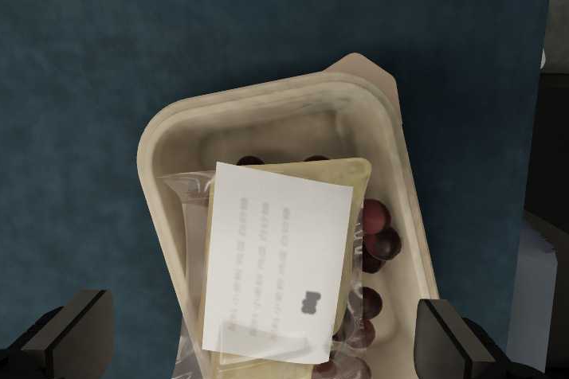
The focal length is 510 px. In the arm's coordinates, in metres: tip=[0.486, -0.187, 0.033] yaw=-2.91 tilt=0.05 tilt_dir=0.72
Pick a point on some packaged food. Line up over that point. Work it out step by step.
Packaged food: at (243, 267)
Going straight down, the gripper lands at: (276, 252)
Error right in the image: about -0.013 m
Error up in the image: about -0.006 m
Image right, in the arm's axes = (cos(yaw), sin(yaw)) = (cos(-2.91), sin(-2.91)) = (-0.973, -0.230)
Image up, in the arm's axes = (-sin(yaw), cos(yaw)) = (0.230, -0.973)
Move = error right * image right + error up * image up = -0.013 * (-0.973, -0.230) + (-0.006) * (0.230, -0.973) = (0.011, 0.009) m
Goal = tip + move = (0.486, -0.187) + (0.011, 0.009) = (0.497, -0.178) m
Distance to move = sqrt(0.011^2 + 0.009^2) = 0.014 m
Lined up already (within 0.02 m)? 0.014 < 0.02, so yes
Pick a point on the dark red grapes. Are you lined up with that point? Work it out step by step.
Dark red grapes: at (382, 237)
Going straight down, the gripper lands at: (276, 252)
Error right in the image: about 0.050 m
Error up in the image: about -0.003 m
Image right, in the arm's axes = (cos(yaw), sin(yaw)) = (cos(-2.91), sin(-2.91)) = (-0.973, -0.230)
Image up, in the arm's axes = (-sin(yaw), cos(yaw)) = (0.230, -0.973)
Move = error right * image right + error up * image up = 0.050 * (-0.973, -0.230) + (-0.003) * (0.230, -0.973) = (-0.049, -0.009) m
Goal = tip + move = (0.486, -0.187) + (-0.049, -0.009) = (0.437, -0.196) m
Distance to move = sqrt((-0.049)^2 + (-0.009)^2) = 0.050 m
Lined up (within 0.02 m)? 0.050 >= 0.02, so no
